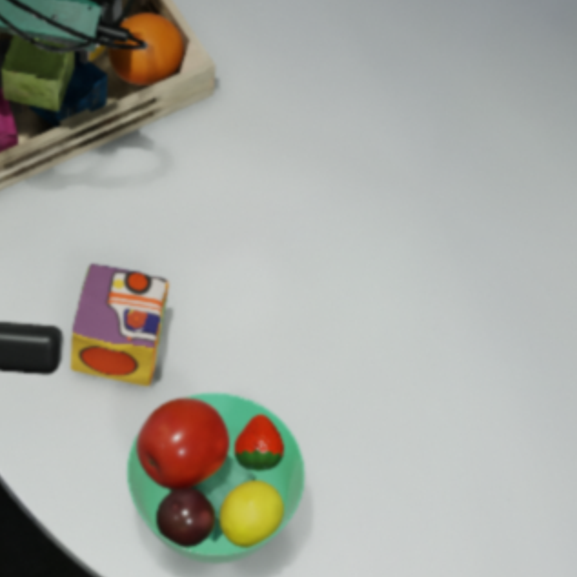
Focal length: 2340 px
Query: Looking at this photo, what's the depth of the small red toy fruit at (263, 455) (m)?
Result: 2.04 m
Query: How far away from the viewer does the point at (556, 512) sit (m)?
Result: 2.13 m
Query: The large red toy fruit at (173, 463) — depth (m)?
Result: 2.00 m
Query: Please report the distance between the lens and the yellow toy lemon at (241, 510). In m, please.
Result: 2.00 m
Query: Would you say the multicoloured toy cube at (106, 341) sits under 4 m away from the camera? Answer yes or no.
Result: yes
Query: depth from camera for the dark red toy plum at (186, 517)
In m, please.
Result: 2.00 m
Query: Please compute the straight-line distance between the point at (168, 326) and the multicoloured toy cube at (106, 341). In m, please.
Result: 0.11 m
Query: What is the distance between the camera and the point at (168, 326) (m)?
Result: 2.19 m
